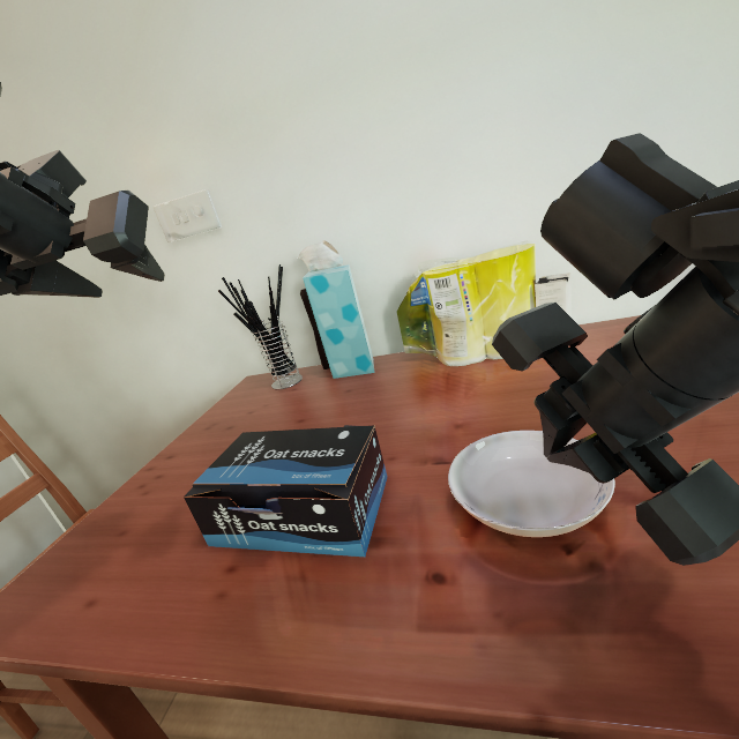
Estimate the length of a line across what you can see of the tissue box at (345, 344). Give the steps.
Real span ~ 12.6 cm
Edge pixels: (341, 326), (354, 375)
Span in pixels = sqrt((354 - 341)**2 + (375 - 326)**2) = 51 px
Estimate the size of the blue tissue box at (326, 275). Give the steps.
Real span ~ 19.8 cm
Edge pixels: (318, 243), (341, 326)
Span in pixels = sqrt((341 - 318)**2 + (326 - 243)**2) = 86 px
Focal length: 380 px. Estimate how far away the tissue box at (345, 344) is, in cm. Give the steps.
Depth = focal length * real span / span in pixels = 380 * 12.6 / 51 = 93.9 cm
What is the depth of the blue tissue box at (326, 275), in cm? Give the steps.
Depth = focal length * real span / span in pixels = 380 * 19.8 / 86 = 87.5 cm
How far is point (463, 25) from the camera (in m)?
0.738
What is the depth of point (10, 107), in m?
0.984
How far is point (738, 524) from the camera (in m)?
0.215
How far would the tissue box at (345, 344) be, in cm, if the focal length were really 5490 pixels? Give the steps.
Depth = focal length * real span / span in pixels = 5490 * 12.6 / 51 = 1356.4 cm
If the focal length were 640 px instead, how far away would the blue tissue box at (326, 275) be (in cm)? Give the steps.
Depth = focal length * real span / span in pixels = 640 * 19.8 / 86 = 147.3 cm
